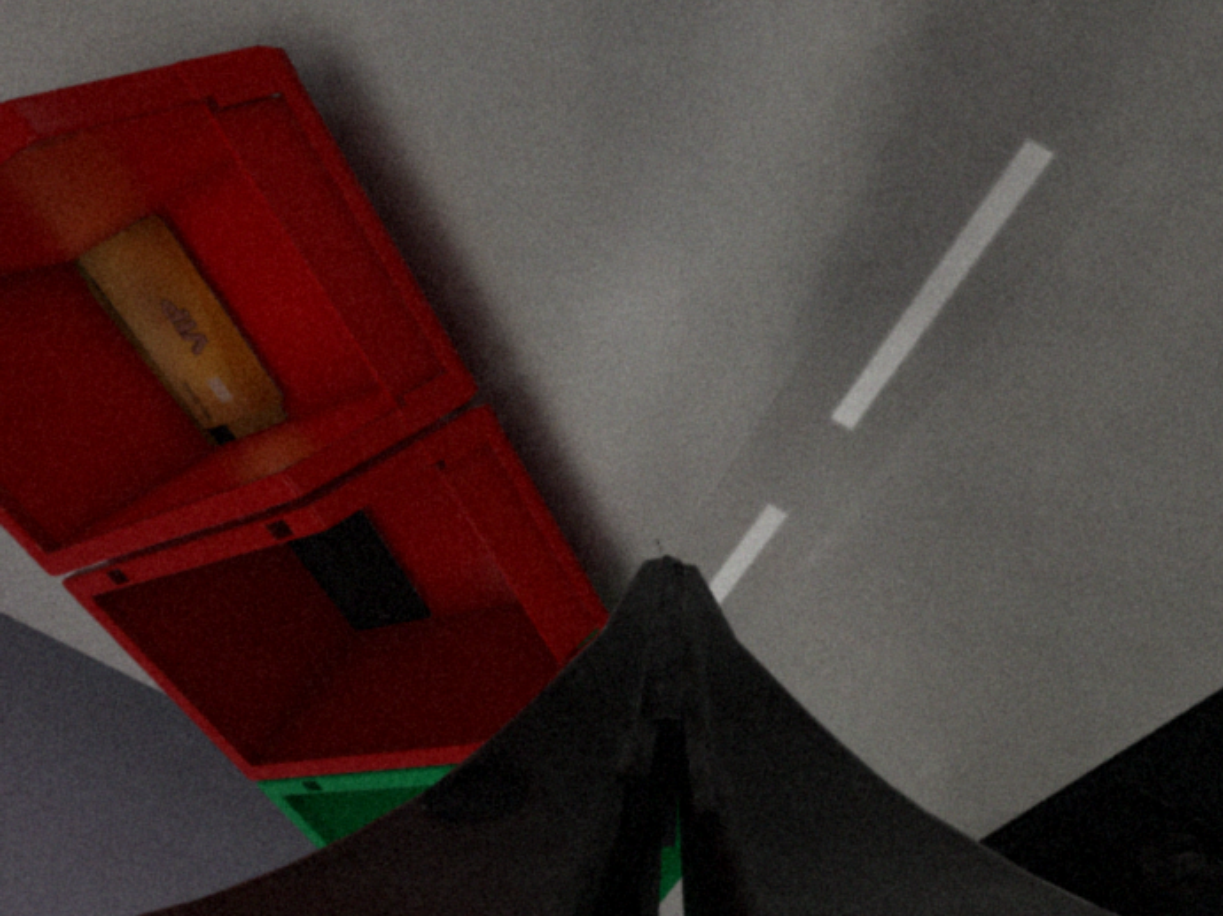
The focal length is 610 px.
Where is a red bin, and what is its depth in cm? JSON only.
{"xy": [75, 395], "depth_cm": 25.1}
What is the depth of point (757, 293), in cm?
21.2
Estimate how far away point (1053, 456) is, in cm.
21.6
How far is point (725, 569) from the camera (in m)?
0.27
